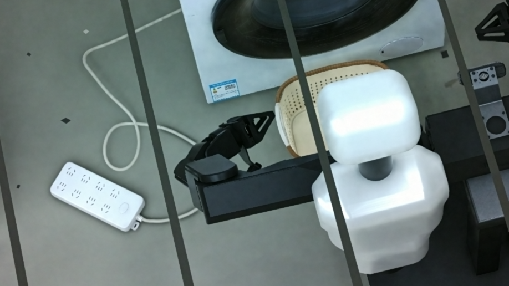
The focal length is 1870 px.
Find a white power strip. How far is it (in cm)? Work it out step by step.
Position in the image: (108, 209)
Opposite edges: (57, 176), (142, 218)
Size in pixels = sqrt((142 - 57)^2 + (218 - 176)^2) = 95 px
Real size: about 23.7 cm
Depth = focal length * real size / size in pixels = 1870 * 23.7 / 95 = 466.5 cm
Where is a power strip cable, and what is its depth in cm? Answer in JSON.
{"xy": [108, 134], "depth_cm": 457.0}
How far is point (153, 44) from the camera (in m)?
4.689
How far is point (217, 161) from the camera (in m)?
3.882
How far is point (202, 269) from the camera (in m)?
4.430
